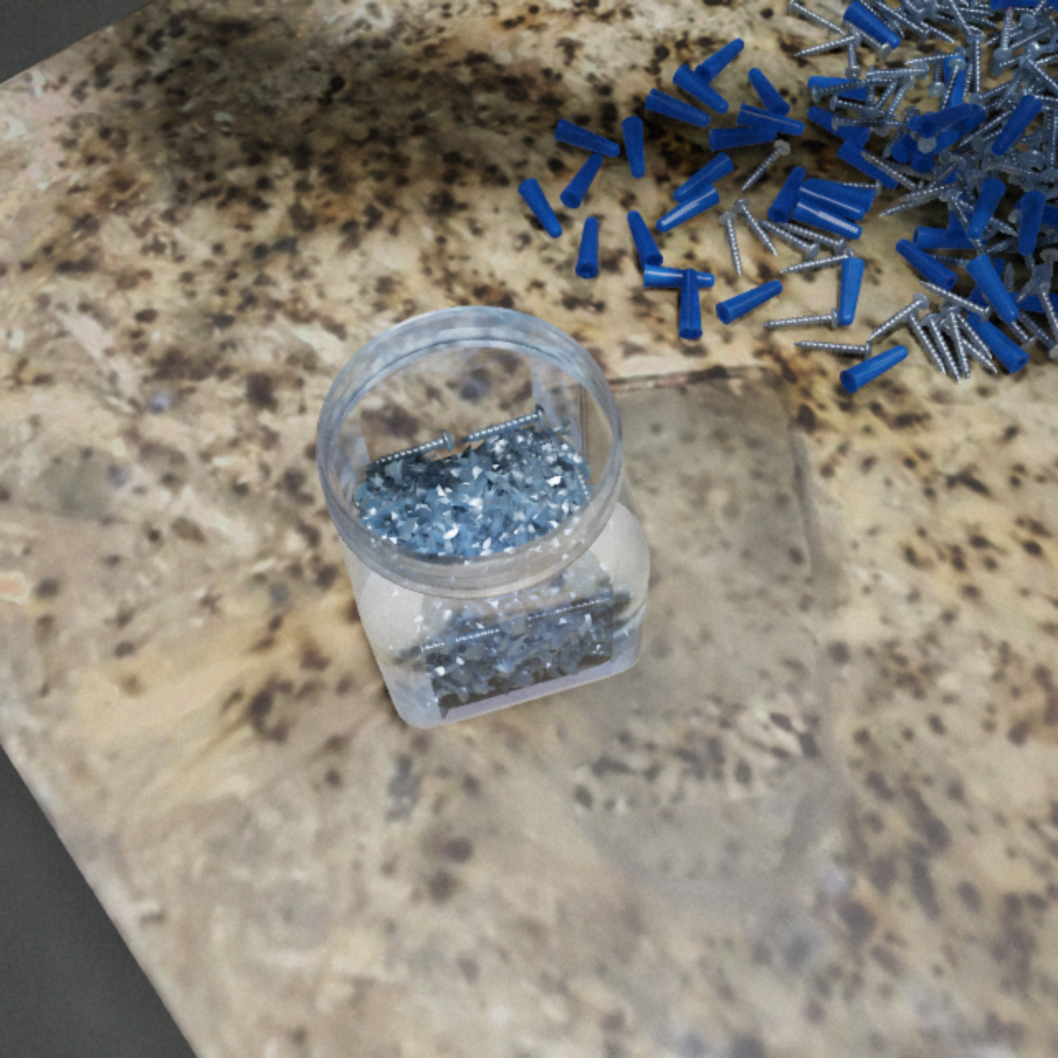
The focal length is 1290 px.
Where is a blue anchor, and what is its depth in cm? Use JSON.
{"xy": [1024, 111], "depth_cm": 52.4}
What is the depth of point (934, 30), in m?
0.571
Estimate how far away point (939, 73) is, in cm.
55.7
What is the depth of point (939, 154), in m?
0.536
